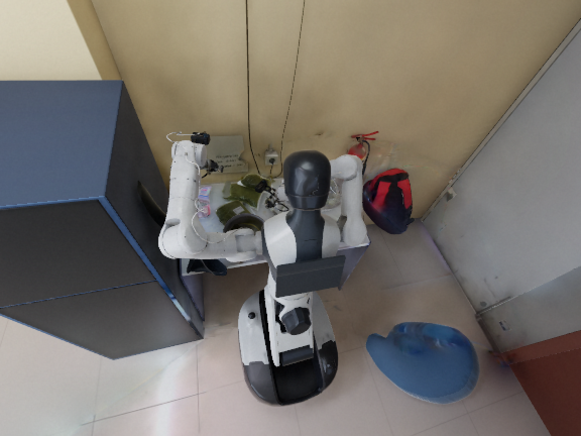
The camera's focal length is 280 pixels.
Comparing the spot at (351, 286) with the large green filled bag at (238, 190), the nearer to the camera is the large green filled bag at (238, 190).
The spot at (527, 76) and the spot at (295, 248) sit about 1.9 meters from each other.
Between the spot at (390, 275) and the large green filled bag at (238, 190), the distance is 1.6 meters.
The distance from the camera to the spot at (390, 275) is 2.5 meters.
